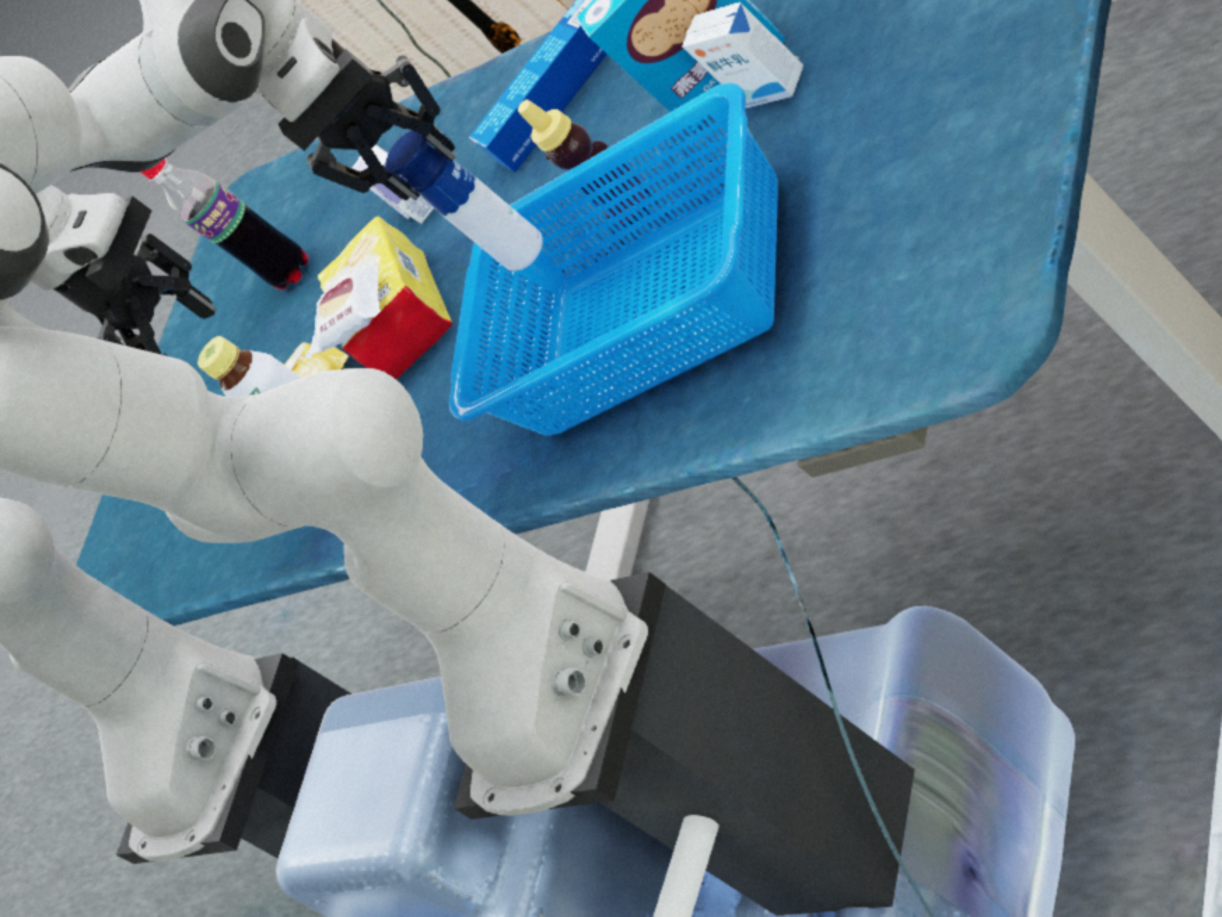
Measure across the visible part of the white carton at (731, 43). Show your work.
Actual size ≈ 12.0 cm
Edge pixels: (700, 14), (788, 97)
Size in the image = √((788 - 700)² + (97 - 14)²) = 121 px
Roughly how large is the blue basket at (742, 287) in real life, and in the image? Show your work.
Actual size ≈ 34.8 cm
Edge pixels: (455, 351), (778, 190)
Size in the image = √((778 - 455)² + (351 - 190)²) = 361 px
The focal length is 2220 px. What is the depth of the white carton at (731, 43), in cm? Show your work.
Depth = focal length × actual size / size in the image = 2220 × 12.0 / 121 = 220.2 cm
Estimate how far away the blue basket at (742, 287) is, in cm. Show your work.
Depth = focal length × actual size / size in the image = 2220 × 34.8 / 361 = 214.0 cm
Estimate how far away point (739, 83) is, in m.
2.198
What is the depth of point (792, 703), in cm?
203.2
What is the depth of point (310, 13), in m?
1.958
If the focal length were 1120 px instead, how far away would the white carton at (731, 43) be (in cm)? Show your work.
Depth = focal length × actual size / size in the image = 1120 × 12.0 / 121 = 111.1 cm
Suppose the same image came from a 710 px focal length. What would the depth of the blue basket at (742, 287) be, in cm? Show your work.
Depth = focal length × actual size / size in the image = 710 × 34.8 / 361 = 68.4 cm
